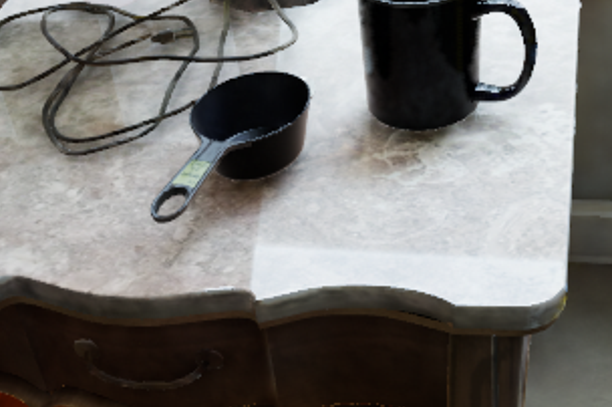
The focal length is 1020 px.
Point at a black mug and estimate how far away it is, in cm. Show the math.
Location: (413, 29)
Edge pixels: (362, 52), (537, 52)
Size in pixels = 537 − 362 = 175 px
Actual size ≈ 11.5 cm
Depth = focal length × actual size / size in pixels = 1020 × 11.5 / 175 = 67.0 cm
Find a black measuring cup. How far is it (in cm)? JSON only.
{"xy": [258, 131], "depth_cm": 74.6}
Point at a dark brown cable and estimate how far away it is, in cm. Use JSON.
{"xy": [105, 37], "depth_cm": 85.9}
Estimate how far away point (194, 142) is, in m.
0.753
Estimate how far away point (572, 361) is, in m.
1.292
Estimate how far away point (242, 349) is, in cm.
68.0
